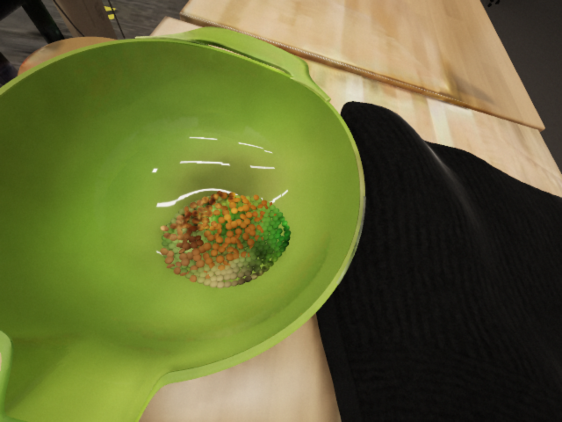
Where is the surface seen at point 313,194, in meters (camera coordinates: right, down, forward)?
(0.026, -0.013, 0.174)

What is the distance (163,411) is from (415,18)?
0.699m

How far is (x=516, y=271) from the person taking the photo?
211 mm

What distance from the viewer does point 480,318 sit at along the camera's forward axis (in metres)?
0.175

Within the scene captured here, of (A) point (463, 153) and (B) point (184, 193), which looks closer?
(B) point (184, 193)

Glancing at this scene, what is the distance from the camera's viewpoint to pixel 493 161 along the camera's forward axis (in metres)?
0.304

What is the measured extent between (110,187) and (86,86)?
6.4 cm

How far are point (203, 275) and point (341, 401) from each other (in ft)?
0.380

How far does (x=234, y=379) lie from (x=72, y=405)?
0.098 metres

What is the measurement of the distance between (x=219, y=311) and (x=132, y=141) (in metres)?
0.142

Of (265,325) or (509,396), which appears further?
(509,396)

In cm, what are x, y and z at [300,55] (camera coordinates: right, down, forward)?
(3.0, -23.3, 33.1)

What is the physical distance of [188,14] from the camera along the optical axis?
311mm

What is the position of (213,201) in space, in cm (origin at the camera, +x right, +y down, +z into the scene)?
(-5.7, -0.8, 18.7)

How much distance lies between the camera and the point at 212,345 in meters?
0.102

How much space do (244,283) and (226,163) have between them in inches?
4.25

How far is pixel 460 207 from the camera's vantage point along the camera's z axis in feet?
0.703

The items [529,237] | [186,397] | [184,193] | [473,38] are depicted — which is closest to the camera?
[186,397]

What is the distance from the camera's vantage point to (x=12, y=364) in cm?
6.7

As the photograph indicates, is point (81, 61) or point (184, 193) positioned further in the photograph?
point (184, 193)

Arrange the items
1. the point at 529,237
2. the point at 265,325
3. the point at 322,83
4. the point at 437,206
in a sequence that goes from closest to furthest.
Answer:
the point at 265,325, the point at 437,206, the point at 529,237, the point at 322,83

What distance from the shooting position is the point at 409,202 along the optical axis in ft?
0.699

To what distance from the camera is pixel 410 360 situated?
0.518ft
